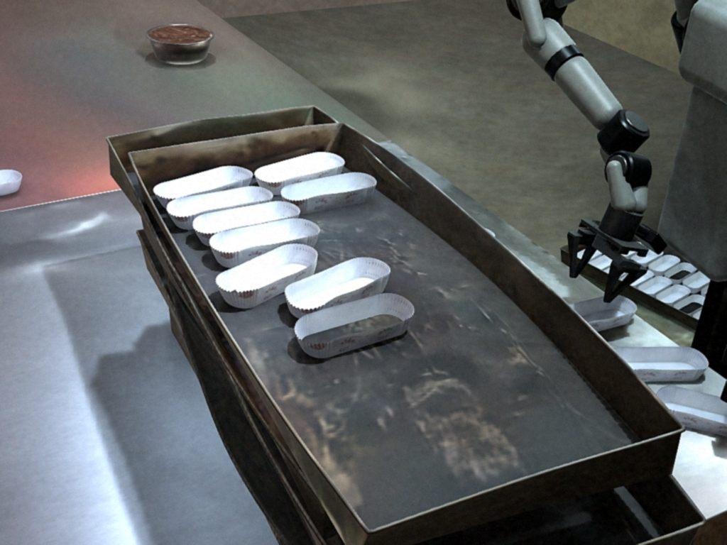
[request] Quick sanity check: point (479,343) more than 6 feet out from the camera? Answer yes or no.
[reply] No.
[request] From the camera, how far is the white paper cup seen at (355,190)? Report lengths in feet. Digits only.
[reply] 4.7
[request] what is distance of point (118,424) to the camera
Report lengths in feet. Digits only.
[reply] 4.3
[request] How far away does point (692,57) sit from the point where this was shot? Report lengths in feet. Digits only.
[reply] 4.7
